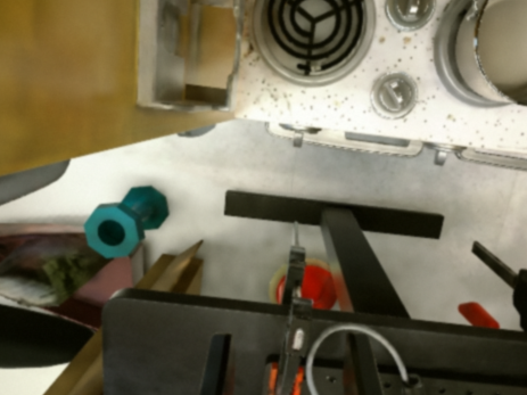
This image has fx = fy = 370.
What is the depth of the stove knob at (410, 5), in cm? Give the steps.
Real size: about 3.4 cm
Edge pixels: (395, 5), (427, 5)
Size in pixels = 427 - 395 = 32 px
Distance from the camera = focal length * real size / size in pixels = 370 * 3.4 / 32 = 39.3 cm
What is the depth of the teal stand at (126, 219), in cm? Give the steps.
Real size: about 11.3 cm
Edge pixels: (110, 202), (144, 238)
Size in pixels = sqrt((144 - 110)^2 + (238 - 202)^2) = 50 px
Distance from the camera = focal length * real size / size in pixels = 370 * 11.3 / 50 = 83.6 cm
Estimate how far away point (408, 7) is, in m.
0.39
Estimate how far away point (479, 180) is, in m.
1.02
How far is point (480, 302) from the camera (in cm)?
110.5
